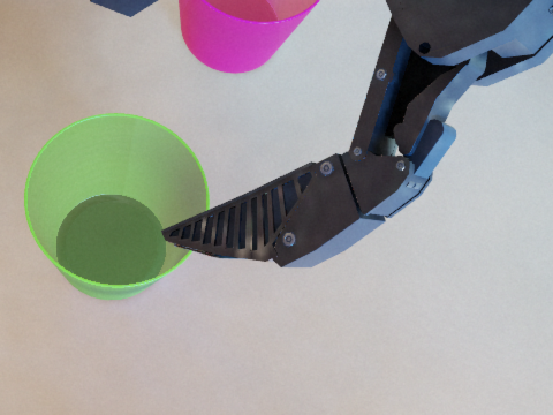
Along the camera's viewing axis, the green plastic cup at pixel <86, 181> is 49 centimetres out.
The depth of the point at <176, 242> is 37 centimetres.
The distance from the green plastic cup at pixel <86, 181> to the point at <176, 242> is 13 centimetres.
The point at <398, 55> sits 33 centimetres from the camera.
Going straight from the point at <463, 32> to the point at <398, 55> covers 3 centimetres.
